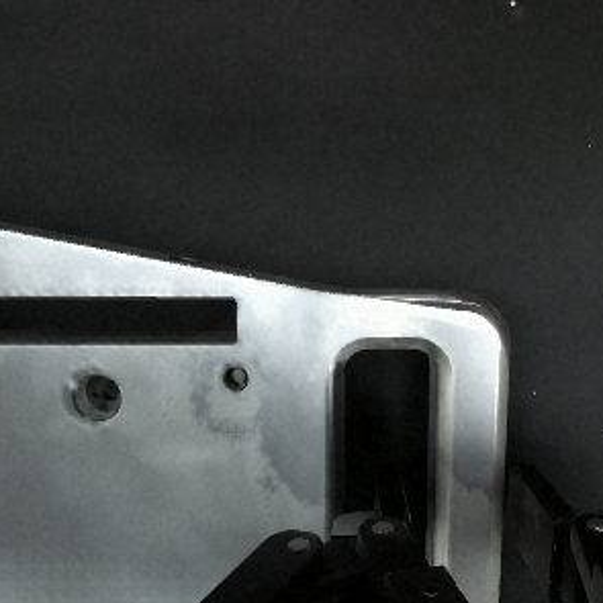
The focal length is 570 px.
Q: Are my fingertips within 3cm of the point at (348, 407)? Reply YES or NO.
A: NO
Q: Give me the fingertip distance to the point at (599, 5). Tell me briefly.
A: My estimate: 14.9cm.
